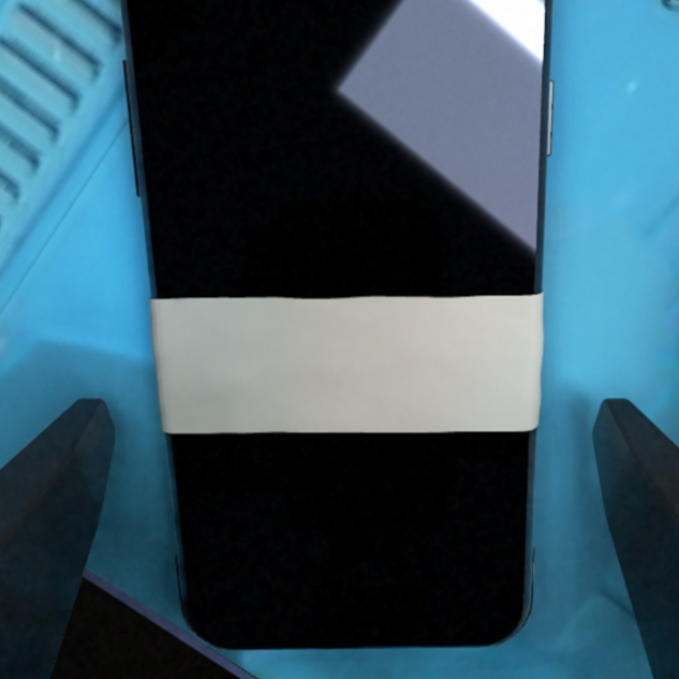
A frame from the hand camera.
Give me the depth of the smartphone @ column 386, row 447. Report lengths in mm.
124 mm.
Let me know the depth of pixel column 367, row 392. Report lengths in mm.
121 mm.
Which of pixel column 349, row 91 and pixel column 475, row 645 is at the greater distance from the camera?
Pixel column 475, row 645.
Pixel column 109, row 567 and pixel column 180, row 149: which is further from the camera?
Pixel column 109, row 567.
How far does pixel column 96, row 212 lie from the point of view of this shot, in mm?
124 mm.
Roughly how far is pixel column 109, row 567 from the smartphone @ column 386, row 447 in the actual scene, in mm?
64 mm.
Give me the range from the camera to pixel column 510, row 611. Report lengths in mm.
132 mm.
